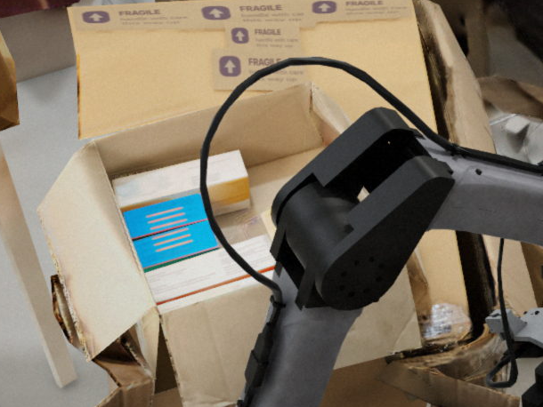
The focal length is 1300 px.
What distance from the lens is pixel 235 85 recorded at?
1576 millimetres

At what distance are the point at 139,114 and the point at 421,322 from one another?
42.8cm

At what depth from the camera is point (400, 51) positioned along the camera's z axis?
1.602 meters

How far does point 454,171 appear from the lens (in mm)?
925

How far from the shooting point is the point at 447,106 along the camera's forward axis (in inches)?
64.49

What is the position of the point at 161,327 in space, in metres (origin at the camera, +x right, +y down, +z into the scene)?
(-0.106, 0.119, 1.255)

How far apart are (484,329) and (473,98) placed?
1.338ft

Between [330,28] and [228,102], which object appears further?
[330,28]

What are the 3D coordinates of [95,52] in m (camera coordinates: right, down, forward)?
(-0.214, -0.184, 1.590)

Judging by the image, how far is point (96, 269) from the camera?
4.298 feet

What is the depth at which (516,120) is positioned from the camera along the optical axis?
2.076 meters

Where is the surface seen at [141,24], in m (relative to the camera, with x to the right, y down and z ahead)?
(-0.161, -0.224, 1.627)

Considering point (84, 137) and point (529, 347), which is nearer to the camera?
point (529, 347)

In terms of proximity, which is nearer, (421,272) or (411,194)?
(411,194)

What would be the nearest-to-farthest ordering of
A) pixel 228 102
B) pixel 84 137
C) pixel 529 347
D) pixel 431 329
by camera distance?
pixel 228 102
pixel 529 347
pixel 431 329
pixel 84 137

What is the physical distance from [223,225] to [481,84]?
0.831m

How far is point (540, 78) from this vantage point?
7.974ft

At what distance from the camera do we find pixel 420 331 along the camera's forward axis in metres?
1.333

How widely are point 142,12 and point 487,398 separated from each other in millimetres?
673

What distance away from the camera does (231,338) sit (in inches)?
49.70

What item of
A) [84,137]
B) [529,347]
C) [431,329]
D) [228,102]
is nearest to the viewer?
[228,102]

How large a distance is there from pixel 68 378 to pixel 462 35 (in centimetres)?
90.7

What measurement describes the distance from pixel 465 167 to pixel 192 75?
0.697 m
